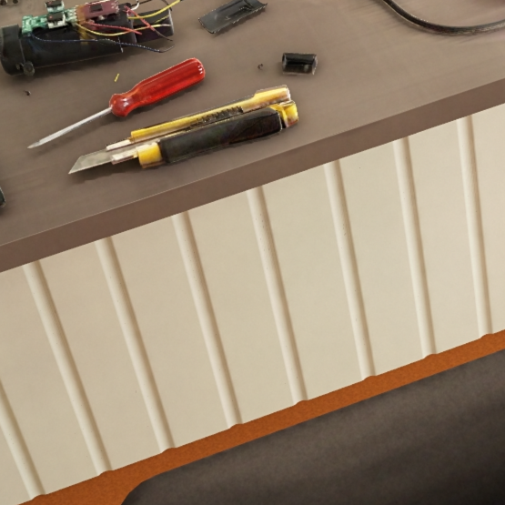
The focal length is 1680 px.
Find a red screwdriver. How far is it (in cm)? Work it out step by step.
Pixel: (177, 73)
Endpoints: (27, 147), (202, 66)
Size in the image = √((202 - 27)² + (147 - 66)²) = 193 px
Physical size ≈ 15.1 cm
Distance = focal length · physical size / size in the image = 1680 · 15.1 / 193 = 131.4 cm
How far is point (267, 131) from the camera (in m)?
1.277
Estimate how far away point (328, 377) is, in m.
2.056
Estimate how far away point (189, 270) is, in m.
1.870
